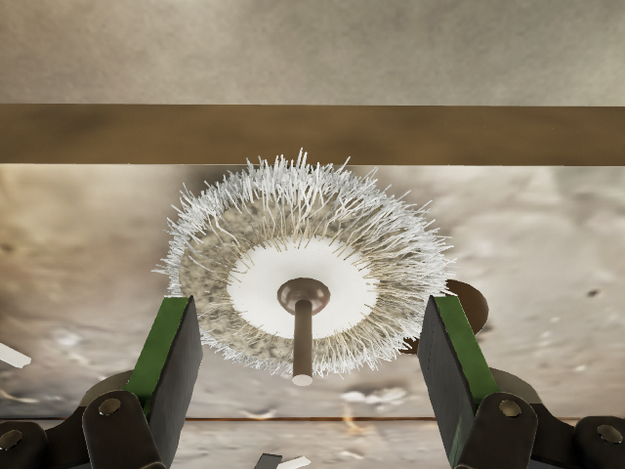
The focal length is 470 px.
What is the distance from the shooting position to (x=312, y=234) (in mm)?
146

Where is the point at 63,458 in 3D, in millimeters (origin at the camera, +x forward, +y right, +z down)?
(98, -52, 47)

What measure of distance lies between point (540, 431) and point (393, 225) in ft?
0.21

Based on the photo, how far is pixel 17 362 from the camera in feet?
0.67

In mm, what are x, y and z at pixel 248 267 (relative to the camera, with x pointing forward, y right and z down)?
(155, -21, 11)

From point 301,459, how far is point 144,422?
0.20m

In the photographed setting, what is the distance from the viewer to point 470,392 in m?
0.11

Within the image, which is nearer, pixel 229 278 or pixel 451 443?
pixel 451 443

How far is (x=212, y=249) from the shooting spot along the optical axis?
151 millimetres

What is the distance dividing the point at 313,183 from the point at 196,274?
0.05 metres

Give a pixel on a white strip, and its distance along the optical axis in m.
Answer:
[5,356], 0.202 m

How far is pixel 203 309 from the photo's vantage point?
0.17m

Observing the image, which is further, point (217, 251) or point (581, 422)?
point (217, 251)

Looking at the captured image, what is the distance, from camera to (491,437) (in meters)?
0.10

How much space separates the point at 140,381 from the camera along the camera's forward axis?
0.365 ft

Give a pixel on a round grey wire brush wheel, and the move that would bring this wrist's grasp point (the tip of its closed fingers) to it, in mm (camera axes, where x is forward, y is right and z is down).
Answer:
(240, 264), offset (2, -23, -15)

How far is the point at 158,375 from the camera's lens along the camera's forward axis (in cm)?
11.3
